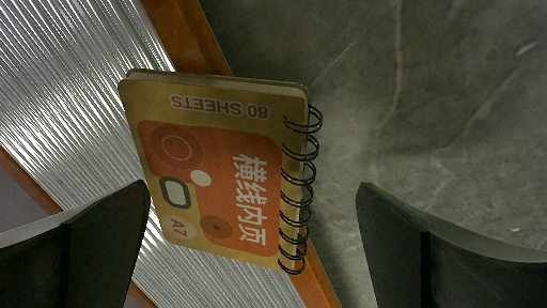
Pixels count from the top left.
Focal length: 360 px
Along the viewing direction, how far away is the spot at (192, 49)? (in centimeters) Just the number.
12.2

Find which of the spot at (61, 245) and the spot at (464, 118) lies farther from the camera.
spot at (464, 118)

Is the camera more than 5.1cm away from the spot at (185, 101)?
yes

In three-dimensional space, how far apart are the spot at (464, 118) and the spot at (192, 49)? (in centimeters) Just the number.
10.1

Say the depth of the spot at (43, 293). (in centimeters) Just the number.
8.5

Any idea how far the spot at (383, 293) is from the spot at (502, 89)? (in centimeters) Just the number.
8.0

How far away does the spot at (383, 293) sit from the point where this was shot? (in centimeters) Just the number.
12.1

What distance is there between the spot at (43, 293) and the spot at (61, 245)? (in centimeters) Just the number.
1.2

